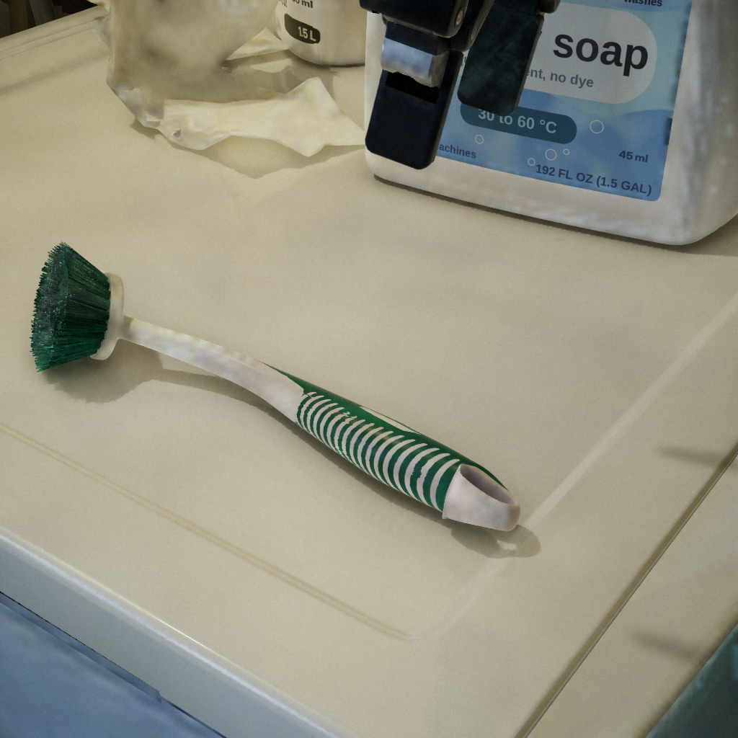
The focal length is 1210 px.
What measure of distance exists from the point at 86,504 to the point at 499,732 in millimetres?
183

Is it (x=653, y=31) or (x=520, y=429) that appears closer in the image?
(x=520, y=429)

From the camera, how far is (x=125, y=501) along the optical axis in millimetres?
465

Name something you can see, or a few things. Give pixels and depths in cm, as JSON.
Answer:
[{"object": "crumpled paper towel", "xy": [192, 110], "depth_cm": 78.9}]

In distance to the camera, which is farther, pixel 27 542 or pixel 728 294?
pixel 728 294

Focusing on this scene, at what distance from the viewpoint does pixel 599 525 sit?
45.6 centimetres

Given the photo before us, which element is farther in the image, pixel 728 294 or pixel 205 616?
pixel 728 294

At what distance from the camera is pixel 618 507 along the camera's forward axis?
46.5 cm

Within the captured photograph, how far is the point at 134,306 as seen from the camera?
59.3 centimetres

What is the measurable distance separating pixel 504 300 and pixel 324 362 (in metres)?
0.105

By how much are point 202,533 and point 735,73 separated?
35.6 centimetres

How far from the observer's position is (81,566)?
0.435 meters

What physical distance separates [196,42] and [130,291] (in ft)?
0.930

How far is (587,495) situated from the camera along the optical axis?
471 millimetres

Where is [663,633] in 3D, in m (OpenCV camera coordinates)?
(0.100, 0.090, 0.411)

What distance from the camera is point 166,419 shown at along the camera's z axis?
0.515 metres

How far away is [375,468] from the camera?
0.467 m

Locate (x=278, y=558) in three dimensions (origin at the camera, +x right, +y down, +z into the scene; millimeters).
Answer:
(-33, 70, 443)
